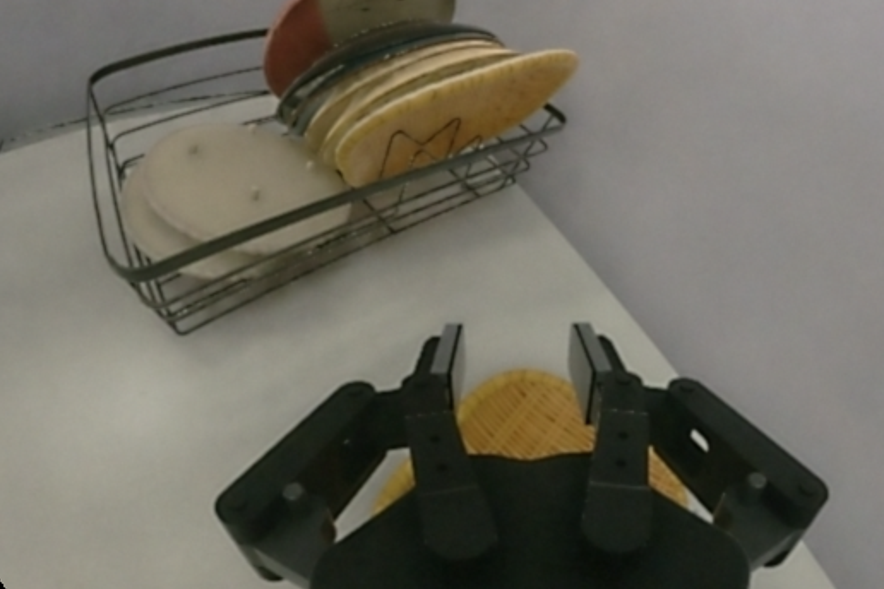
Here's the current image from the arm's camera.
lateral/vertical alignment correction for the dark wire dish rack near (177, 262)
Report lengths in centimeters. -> Left by 15.7 centimetres, up by 3.1 centimetres
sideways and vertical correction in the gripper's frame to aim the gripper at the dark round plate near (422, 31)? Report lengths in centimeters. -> Left by 6.3 centimetres, up by 15.6 centimetres
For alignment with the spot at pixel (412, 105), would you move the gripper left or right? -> Left
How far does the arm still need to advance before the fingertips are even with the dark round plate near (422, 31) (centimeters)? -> 16.4 centimetres
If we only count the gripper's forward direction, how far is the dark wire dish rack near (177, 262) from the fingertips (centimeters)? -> 0.8 centimetres
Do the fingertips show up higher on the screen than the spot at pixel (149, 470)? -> Yes
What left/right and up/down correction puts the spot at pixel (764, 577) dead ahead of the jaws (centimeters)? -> Right by 23.9 centimetres, down by 27.8 centimetres
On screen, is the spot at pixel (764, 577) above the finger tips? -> No
